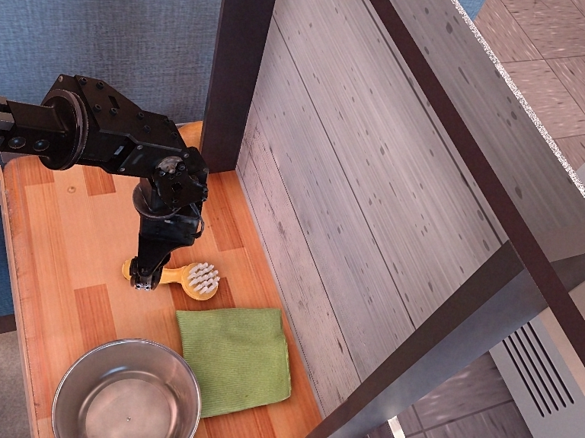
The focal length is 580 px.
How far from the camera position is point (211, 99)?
1.855 feet

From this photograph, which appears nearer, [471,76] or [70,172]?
[471,76]

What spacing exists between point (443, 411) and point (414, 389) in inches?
33.38

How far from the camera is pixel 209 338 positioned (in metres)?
0.566

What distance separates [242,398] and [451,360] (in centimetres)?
27.9

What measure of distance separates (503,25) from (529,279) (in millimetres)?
1896

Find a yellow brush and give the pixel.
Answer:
(201, 285)

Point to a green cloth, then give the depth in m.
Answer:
(249, 355), 0.566 m

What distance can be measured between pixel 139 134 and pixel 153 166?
0.103ft

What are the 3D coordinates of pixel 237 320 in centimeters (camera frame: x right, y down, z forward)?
(-5.5, 10.2, 58.5)

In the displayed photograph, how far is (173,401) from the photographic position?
1.742ft

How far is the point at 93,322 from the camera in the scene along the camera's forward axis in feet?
1.825

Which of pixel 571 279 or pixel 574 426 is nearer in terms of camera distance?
pixel 571 279

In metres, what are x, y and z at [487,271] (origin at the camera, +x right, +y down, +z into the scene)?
(0.075, 0.020, 0.224)

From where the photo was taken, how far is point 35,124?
1.056ft

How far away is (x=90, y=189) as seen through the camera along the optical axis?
2.079 feet

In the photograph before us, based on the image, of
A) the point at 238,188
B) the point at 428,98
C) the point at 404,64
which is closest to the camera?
the point at 428,98

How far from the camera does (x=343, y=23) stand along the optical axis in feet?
1.281

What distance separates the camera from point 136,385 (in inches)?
20.96
